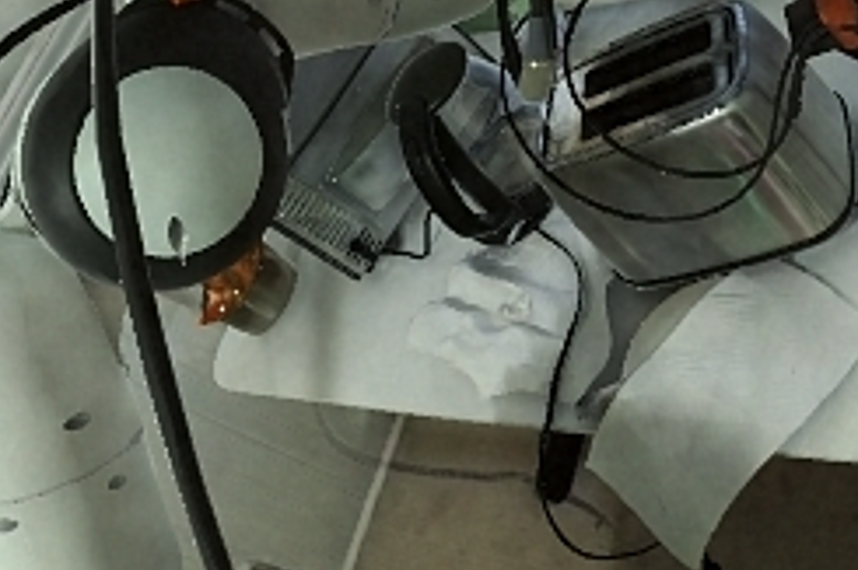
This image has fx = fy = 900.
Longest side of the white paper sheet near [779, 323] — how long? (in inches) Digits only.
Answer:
10.3
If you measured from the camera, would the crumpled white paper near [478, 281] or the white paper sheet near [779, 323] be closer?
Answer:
white paper sheet
